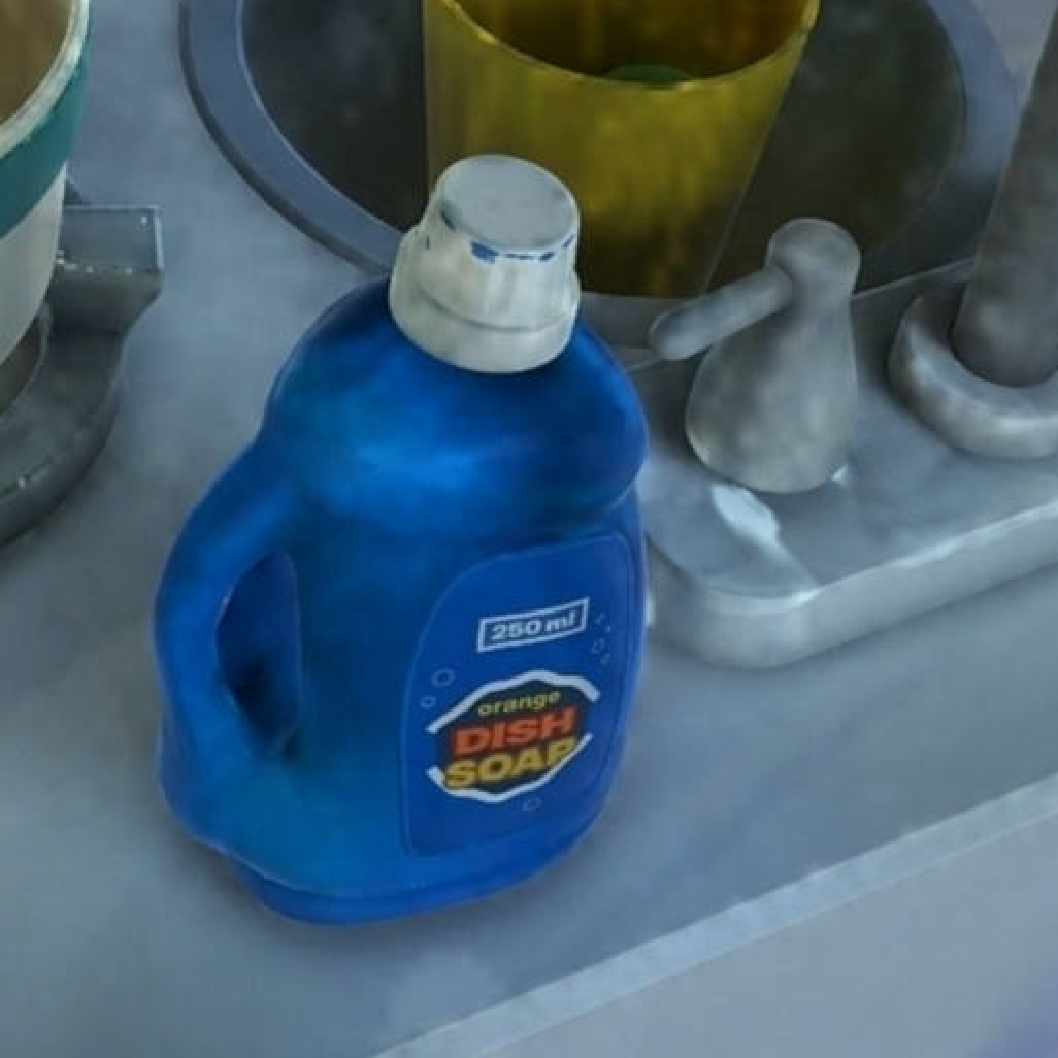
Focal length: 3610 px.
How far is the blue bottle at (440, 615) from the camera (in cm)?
54.2
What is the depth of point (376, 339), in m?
0.490
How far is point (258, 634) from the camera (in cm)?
52.6
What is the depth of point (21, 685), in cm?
56.9
